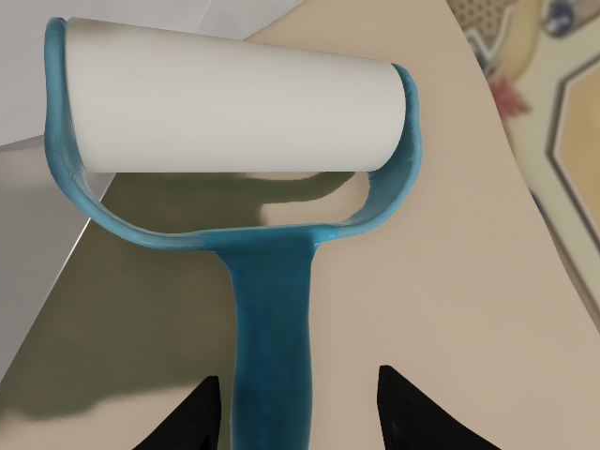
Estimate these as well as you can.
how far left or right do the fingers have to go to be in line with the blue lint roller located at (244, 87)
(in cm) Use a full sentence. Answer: The off-center distance of the blue lint roller located at (244, 87) from the gripper centerline is 1.4 cm to the left.
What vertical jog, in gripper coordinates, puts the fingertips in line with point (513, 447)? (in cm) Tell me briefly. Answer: Go 7.2 cm down.
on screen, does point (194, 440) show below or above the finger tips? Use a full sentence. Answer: Point (194, 440) appears below the finger tips in the picture.
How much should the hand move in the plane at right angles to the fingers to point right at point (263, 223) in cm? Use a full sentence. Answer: The planar move that aligns the end effector with point (263, 223) is 1.3 cm to the left and 3.2 cm up.
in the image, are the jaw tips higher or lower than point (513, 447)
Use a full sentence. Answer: In the image, the jaw tips appear higher than point (513, 447).
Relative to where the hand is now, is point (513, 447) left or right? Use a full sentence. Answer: With respect to the fingers, point (513, 447) is located on the right.
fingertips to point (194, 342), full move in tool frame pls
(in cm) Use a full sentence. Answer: Shift 4.0 cm to the left, 1.0 cm down and 3.5 cm forward.
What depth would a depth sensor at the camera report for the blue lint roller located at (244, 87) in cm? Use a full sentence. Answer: In camera coordinates, the blue lint roller located at (244, 87) has a depth of 9.5 cm.
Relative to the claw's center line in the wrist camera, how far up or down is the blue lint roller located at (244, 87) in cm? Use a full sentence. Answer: In the end effector frame, the vertical misalignment between the approach axis and the blue lint roller located at (244, 87) is 8.3 cm up.
